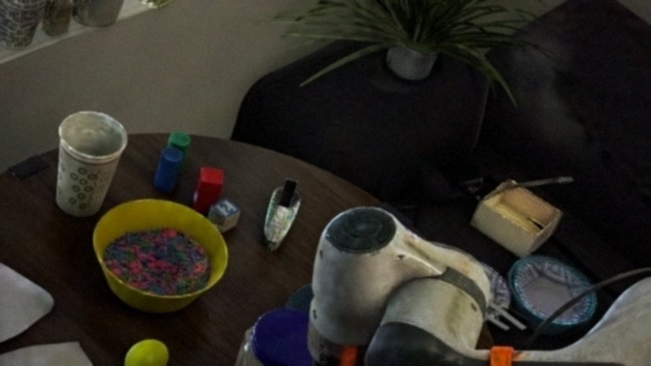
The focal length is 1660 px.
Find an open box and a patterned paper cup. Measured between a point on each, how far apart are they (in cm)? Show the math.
Open box: at (489, 218), depth ≈ 337.1 cm
Patterned paper cup: at (94, 148), depth ≈ 223.7 cm
Gap across the image ≈ 65.6 cm
Depth gap = 337.1 - 223.7 = 113.4 cm
Straight-line distance = sqrt(gap across the image^2 + depth gap^2) = sqrt(65.6^2 + 113.4^2) = 131.0 cm
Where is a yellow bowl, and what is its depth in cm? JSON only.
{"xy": [107, 231], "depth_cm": 215.9}
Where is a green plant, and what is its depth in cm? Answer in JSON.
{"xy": [408, 40], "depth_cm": 335.5}
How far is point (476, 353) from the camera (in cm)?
157.5
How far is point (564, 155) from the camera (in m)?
3.47
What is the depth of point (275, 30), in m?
3.29
